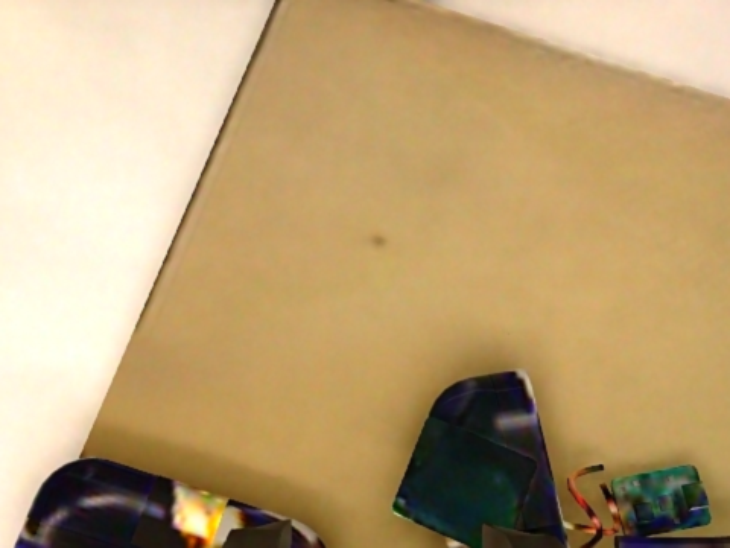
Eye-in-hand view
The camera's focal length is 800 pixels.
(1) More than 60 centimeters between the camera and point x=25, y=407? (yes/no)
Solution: no
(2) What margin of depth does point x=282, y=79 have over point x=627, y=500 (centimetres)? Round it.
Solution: 4 centimeters
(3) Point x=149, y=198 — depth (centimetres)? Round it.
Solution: 31 centimeters
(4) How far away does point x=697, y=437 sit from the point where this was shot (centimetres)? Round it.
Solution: 29 centimeters
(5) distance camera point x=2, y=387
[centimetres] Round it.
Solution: 29 centimeters
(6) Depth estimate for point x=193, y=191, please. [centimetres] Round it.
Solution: 31 centimeters
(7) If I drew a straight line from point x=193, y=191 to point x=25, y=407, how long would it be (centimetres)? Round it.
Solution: 10 centimeters
